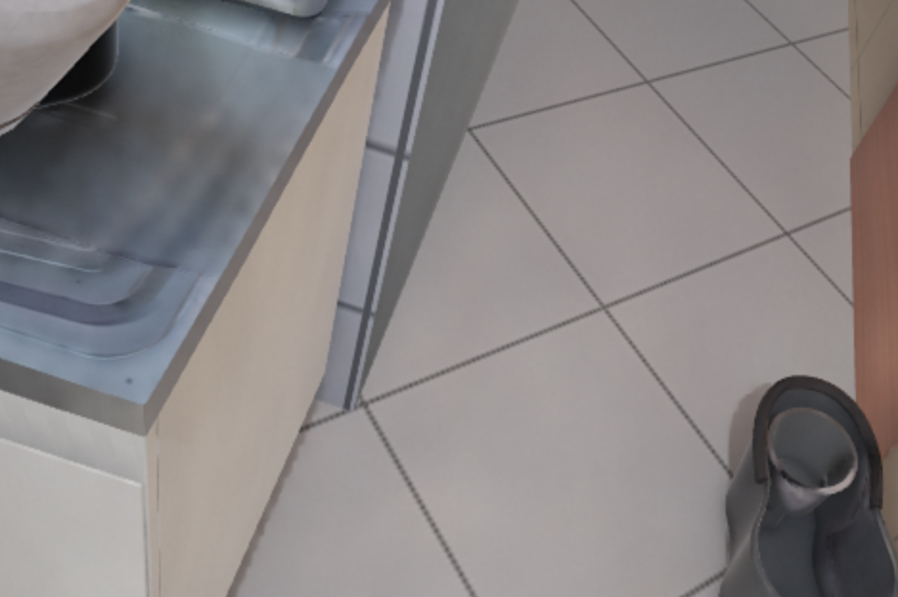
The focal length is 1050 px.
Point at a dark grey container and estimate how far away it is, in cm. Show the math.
Position in the image: (785, 502)
Edges: (726, 506), (882, 506)
Size in the image = 882 − 726 = 156 px
Physical size ≈ 23.4 cm
Depth = focal length × physical size / size in the image = 1050 × 23.4 / 156 = 157.5 cm
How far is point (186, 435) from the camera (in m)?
0.767
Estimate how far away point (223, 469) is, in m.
0.951
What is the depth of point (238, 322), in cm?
81.6
